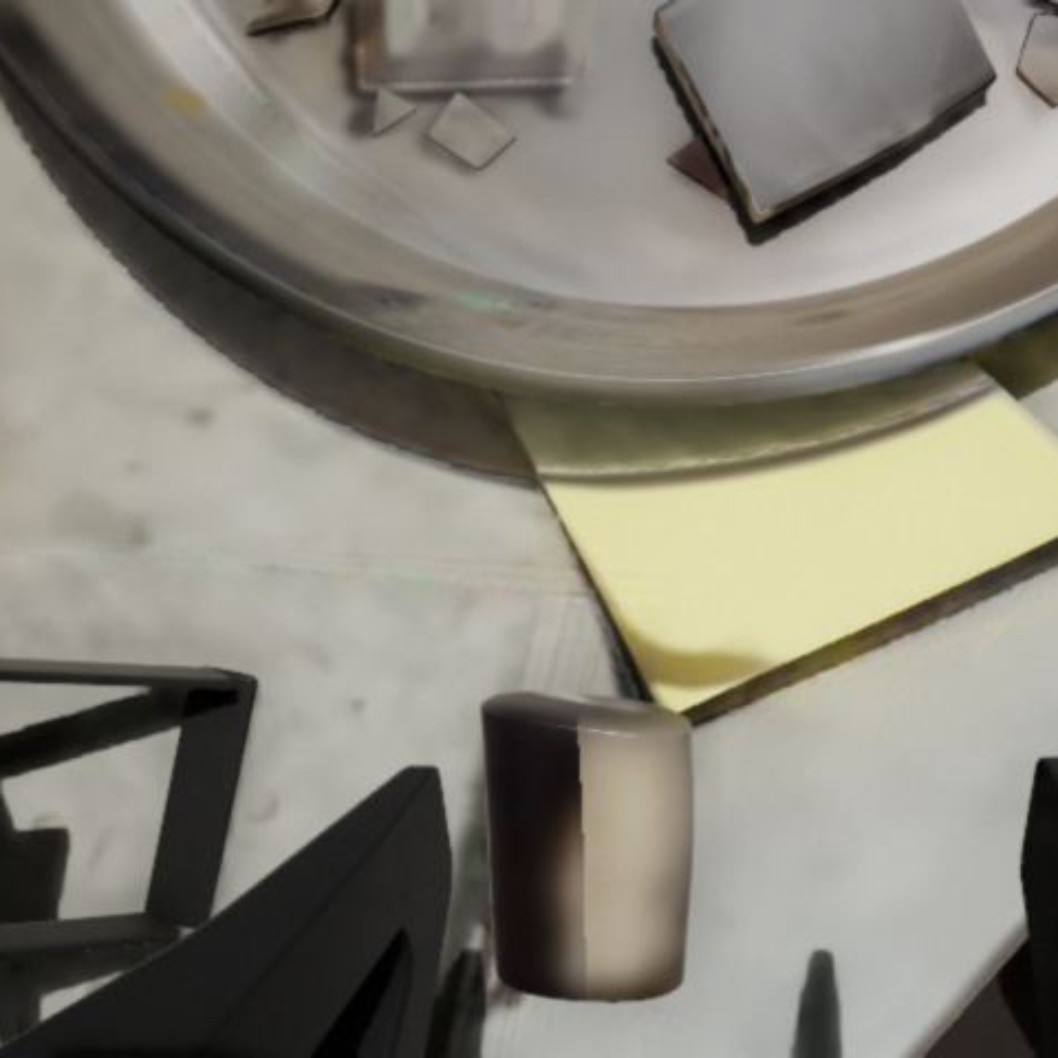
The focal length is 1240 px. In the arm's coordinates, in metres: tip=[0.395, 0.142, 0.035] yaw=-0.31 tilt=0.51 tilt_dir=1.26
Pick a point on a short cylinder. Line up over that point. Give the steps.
Short cylinder: pixel (616, 895)
Spot straight below the gripper: (738, 680)
Error right in the image ≈ -0.017 m
Error up in the image ≈ -0.028 m
Image right, in the arm's axes = (cos(yaw), sin(yaw)) = (cos(-0.31), sin(-0.31)) = (0.952, -0.305)
Image up, in the arm's axes = (-sin(yaw), cos(yaw)) = (0.305, 0.952)
Move = error right * image right + error up * image up = -0.017 * (0.952, -0.305) + (-0.028) * (0.305, 0.952) = (-0.025, -0.021) m
Target = tip + move = (0.395, 0.142) + (-0.025, -0.021) = (0.370, 0.121) m
Distance to move = sqrt((-0.025)^2 + (-0.021)^2) = 0.033 m
Lined up to begin with (within 0.02 m)? 0.033 >= 0.02, so no
